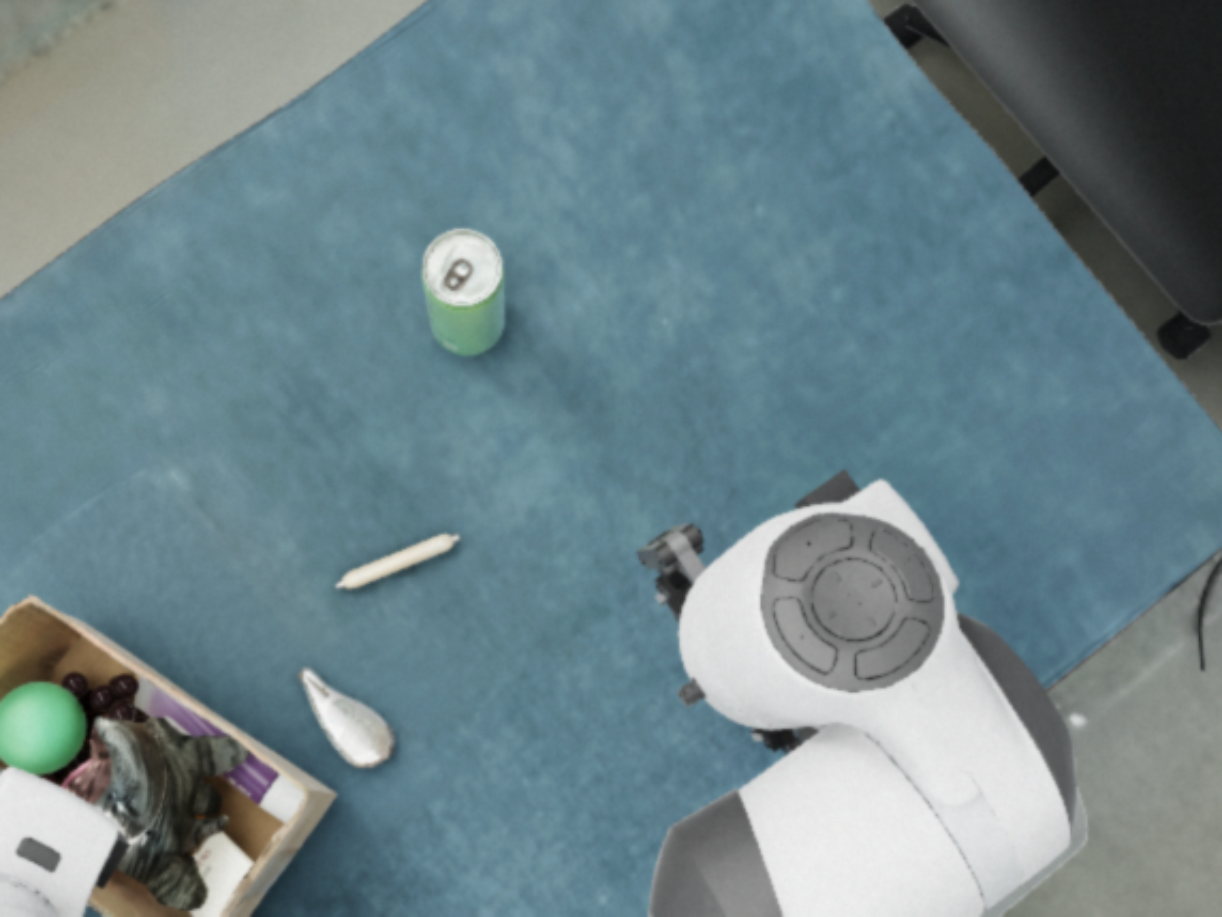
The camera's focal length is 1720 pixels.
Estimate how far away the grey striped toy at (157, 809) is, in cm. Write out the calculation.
Real size: about 11.5 cm
Endpoints: (64, 782), (223, 828)
Apparent size = sqrt((223 - 64)^2 + (828 - 782)^2) = 166 px
Depth = focal length * real size / apparent size = 1720 * 11.5 / 166 = 119.2 cm
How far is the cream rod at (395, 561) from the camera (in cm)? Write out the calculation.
Real size: about 9.9 cm
Endpoints: (335, 586), (459, 536)
Apparent size = sqrt((459 - 335)^2 + (586 - 536)^2) = 134 px
Depth = focal length * real size / apparent size = 1720 * 9.9 / 134 = 127.1 cm
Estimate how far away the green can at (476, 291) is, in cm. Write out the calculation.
Real size: about 5.5 cm
Endpoints: (425, 291), (504, 291)
Apparent size = 504 - 425 = 79 px
Depth = focal length * real size / apparent size = 1720 * 5.5 / 79 = 119.7 cm
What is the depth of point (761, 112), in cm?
136.2
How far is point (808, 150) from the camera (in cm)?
135.7
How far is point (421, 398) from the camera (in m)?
1.311
